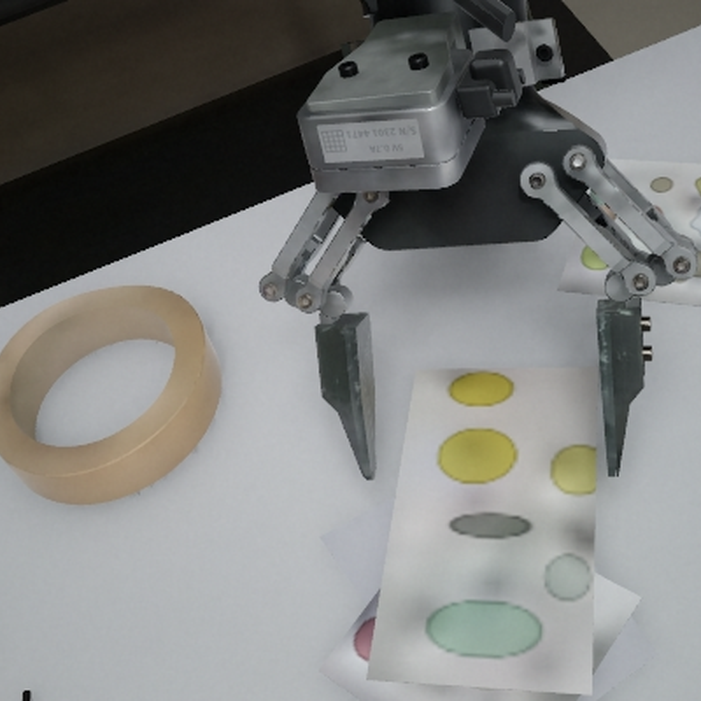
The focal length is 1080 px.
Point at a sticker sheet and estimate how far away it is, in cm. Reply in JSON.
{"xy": [486, 495], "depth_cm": 39.0}
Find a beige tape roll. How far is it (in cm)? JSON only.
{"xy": [107, 311], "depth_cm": 48.0}
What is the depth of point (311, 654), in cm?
37.6
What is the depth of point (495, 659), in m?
0.347
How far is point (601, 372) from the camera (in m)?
0.349
